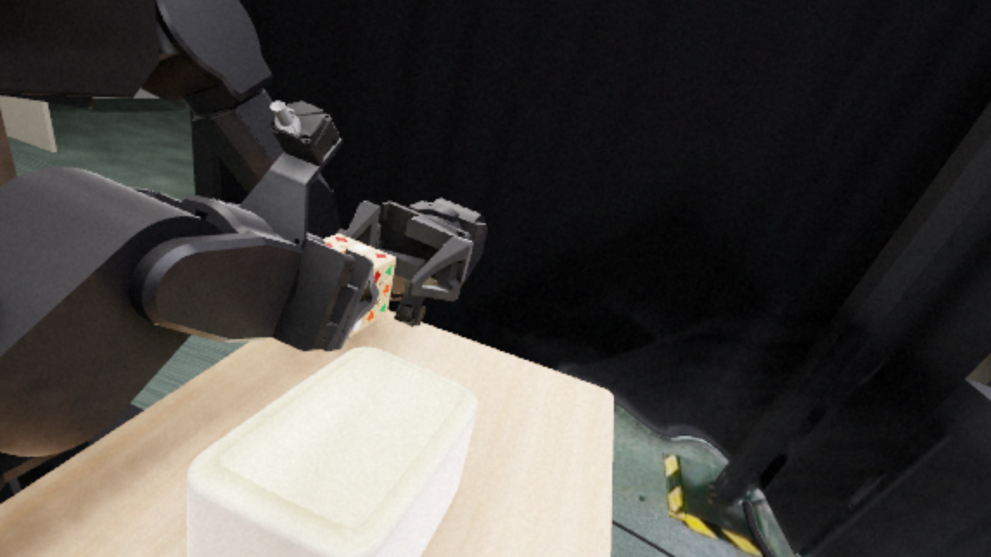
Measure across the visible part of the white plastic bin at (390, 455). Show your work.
Actual size ≈ 22.0 cm
Opposite edges: (226, 436), (425, 549)
Size in the image = √((425 − 226)² + (549 − 436)²) = 229 px
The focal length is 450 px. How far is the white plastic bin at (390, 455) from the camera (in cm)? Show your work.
Distance = focal length × actual size ÷ size in the image = 450 × 22.0 ÷ 229 = 43.2 cm
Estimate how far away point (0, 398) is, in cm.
15.0
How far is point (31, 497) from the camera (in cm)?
42.8
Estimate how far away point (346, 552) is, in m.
0.334
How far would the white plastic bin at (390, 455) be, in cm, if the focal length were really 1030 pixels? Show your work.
Distance = focal length × actual size ÷ size in the image = 1030 × 22.0 ÷ 229 = 99.0 cm
